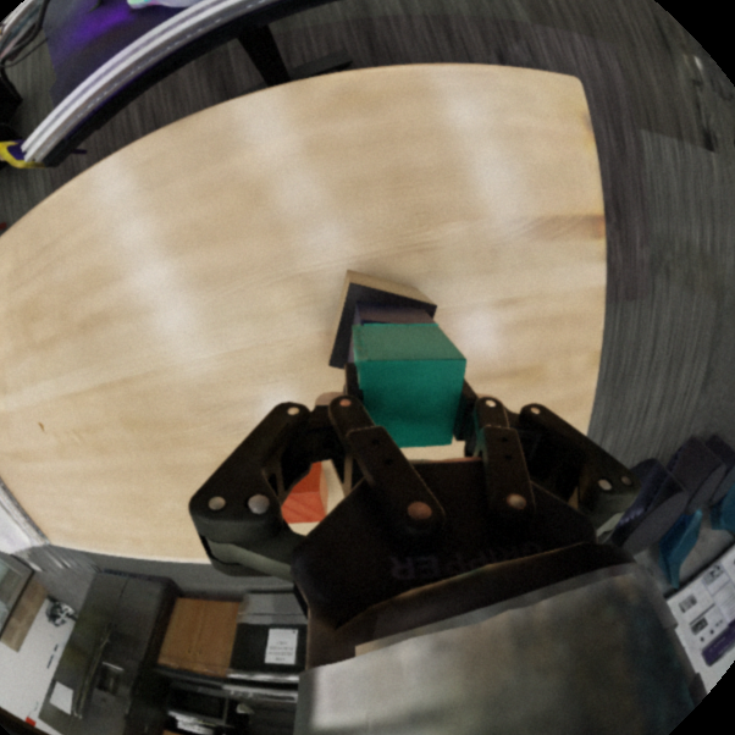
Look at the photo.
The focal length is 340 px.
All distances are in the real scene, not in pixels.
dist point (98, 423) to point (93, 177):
30.2 cm.
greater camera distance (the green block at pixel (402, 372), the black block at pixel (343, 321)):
The black block.
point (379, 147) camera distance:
24.6 cm.
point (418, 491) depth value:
7.7 cm.
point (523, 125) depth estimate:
23.9 cm.
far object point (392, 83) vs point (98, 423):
Point (98, 423).
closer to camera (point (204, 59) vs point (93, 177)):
Point (93, 177).
